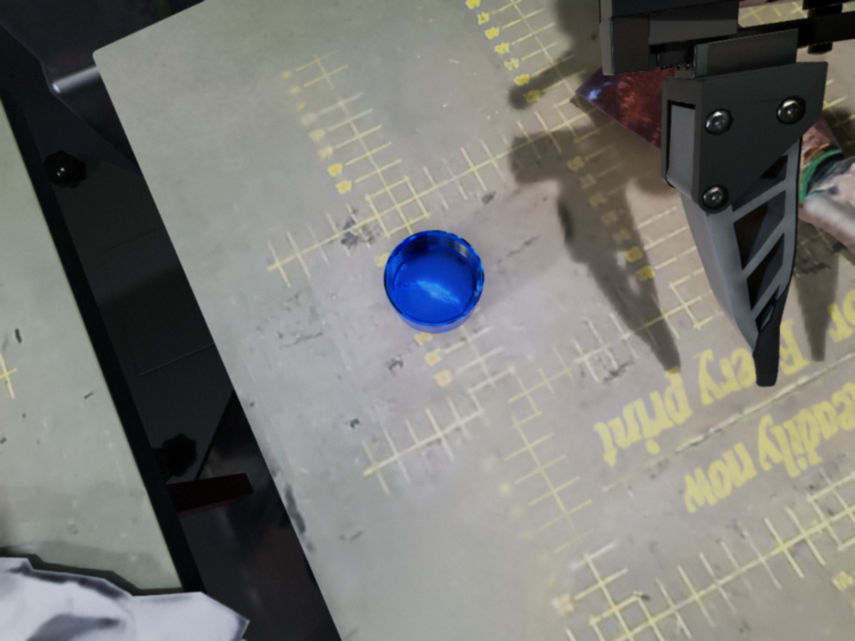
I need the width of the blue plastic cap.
Maybe 4.1 cm.
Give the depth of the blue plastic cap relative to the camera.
The depth is 24.1 cm.
